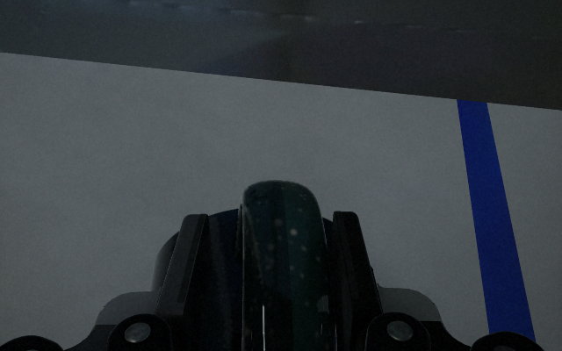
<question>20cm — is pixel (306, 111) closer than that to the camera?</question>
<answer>no</answer>
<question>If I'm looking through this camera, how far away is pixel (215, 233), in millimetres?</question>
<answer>177mm</answer>
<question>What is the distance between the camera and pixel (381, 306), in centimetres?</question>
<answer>10.1cm</answer>
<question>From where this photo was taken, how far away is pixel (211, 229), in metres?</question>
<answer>0.179m</answer>
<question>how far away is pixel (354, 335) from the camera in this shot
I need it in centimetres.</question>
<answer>10.0cm</answer>
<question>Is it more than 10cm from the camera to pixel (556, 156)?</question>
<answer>yes</answer>
